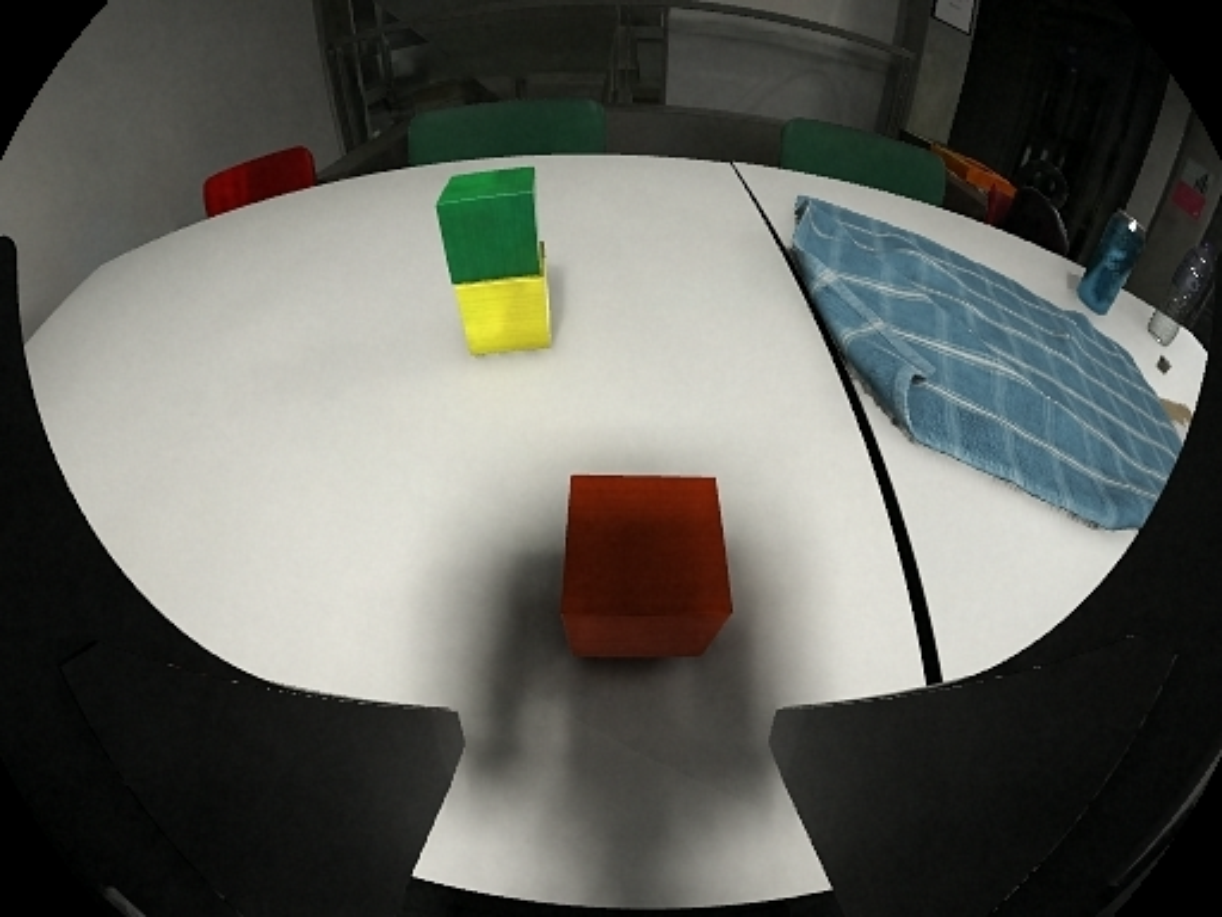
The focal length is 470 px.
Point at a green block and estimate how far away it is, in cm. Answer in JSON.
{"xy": [473, 235], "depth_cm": 21.7}
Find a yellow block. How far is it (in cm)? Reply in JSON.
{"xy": [526, 302], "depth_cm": 25.2}
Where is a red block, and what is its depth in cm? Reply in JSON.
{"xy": [671, 581], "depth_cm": 13.4}
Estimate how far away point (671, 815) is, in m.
0.129
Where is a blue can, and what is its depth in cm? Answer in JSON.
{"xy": [1101, 266], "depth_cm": 36.7}
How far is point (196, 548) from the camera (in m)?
0.185
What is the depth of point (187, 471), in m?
0.217
